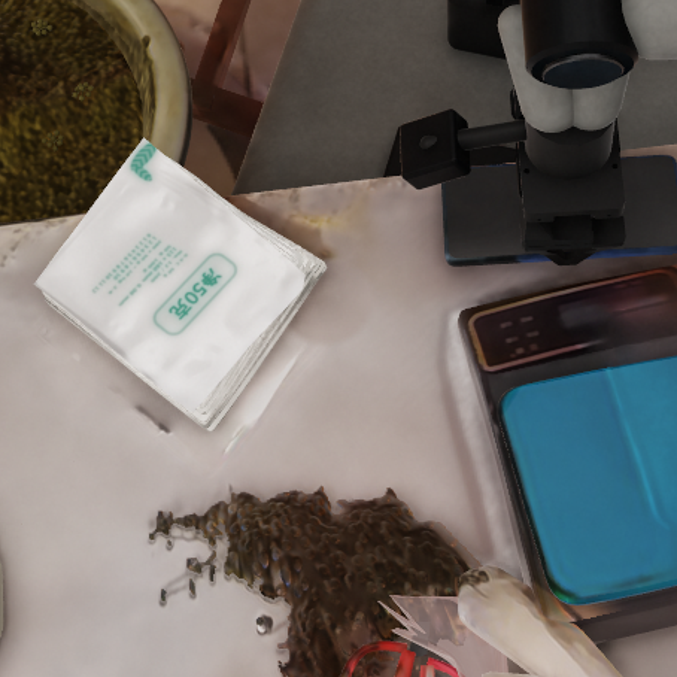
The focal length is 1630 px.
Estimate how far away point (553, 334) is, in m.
1.069
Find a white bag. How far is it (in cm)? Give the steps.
Position in the image: (179, 273)
Endpoints: (110, 347), (226, 209)
Size in pixels = √((226 - 110)² + (347 - 209)²) = 180 px
Physical size ≈ 12.4 cm
Depth = focal length · physical size / size in pixels = 1630 · 12.4 / 180 = 112.3 cm
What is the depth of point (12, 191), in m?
1.304
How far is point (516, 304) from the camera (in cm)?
109.8
